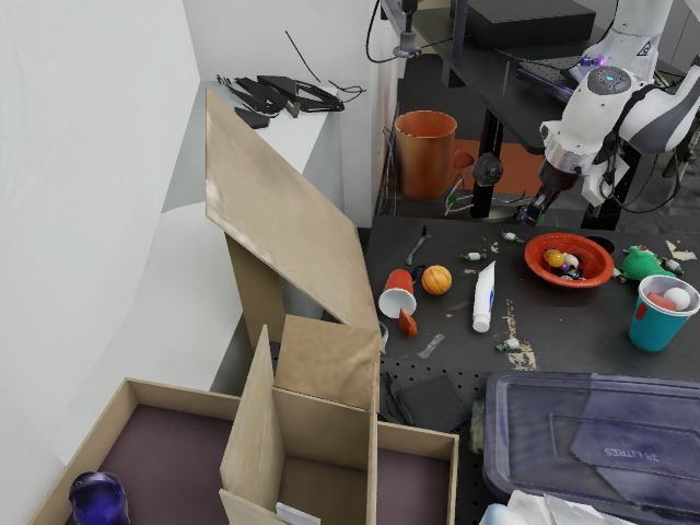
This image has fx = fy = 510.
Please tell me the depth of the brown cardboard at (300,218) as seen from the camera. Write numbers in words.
One thousand one millimetres
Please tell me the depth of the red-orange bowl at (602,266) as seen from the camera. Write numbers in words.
One thousand sixty-two millimetres
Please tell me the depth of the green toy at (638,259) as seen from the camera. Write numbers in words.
One thousand fifty-five millimetres
